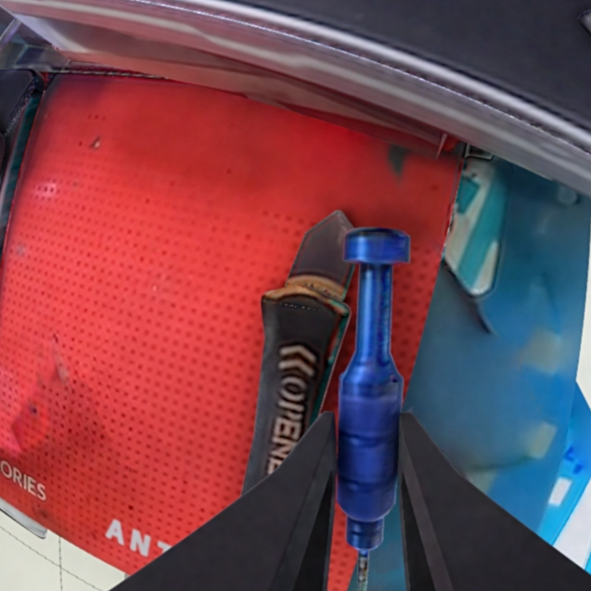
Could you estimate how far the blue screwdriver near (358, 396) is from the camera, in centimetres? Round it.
About 11 cm from the camera.
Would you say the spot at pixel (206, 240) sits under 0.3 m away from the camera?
Yep.
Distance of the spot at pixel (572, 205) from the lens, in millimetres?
That's 124 mm.
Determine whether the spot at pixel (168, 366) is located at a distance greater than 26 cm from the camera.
Nope.
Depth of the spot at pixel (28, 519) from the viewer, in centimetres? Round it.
About 17 cm.
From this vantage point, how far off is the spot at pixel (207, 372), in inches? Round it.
It's 6 in away.
